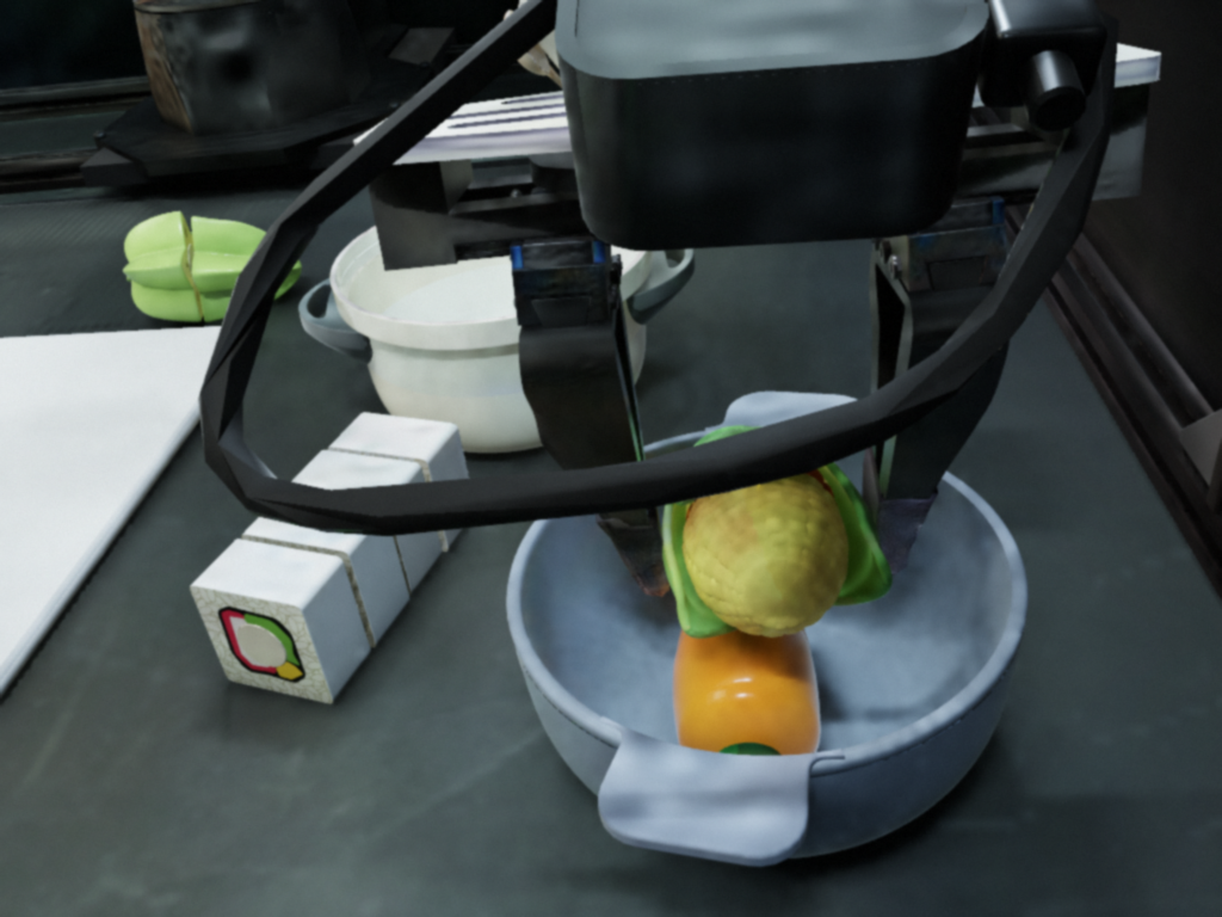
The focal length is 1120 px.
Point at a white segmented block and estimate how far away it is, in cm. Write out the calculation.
Position in the image: (444, 444)
Edges: (335, 439), (464, 455)
Size in pixels = √((464 − 335)² + (455 − 439)²) = 130 px
Physical size ≈ 4.1 cm
Distance from the camera = focal length × physical size ÷ size in pixels = 1120 × 4.1 ÷ 130 = 35.3 cm
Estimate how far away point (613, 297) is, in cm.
23.0
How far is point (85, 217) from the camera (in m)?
0.669
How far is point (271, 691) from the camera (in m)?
0.321
